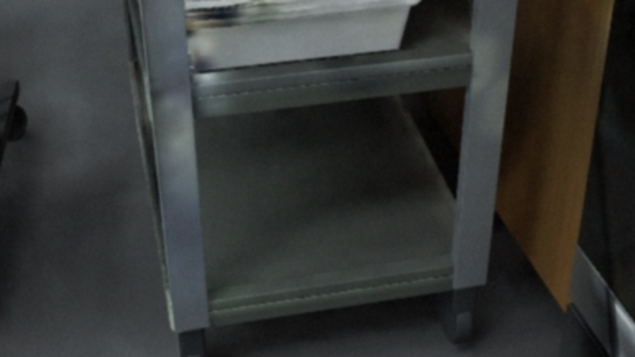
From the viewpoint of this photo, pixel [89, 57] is 7.6 ft away.
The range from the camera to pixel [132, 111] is 7.1 ft.
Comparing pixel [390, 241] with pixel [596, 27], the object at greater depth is pixel [390, 241].
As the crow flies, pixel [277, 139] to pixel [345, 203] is 0.6 ft.
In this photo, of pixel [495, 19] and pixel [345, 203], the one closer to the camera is pixel [495, 19].
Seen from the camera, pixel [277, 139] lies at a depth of 6.0 ft.
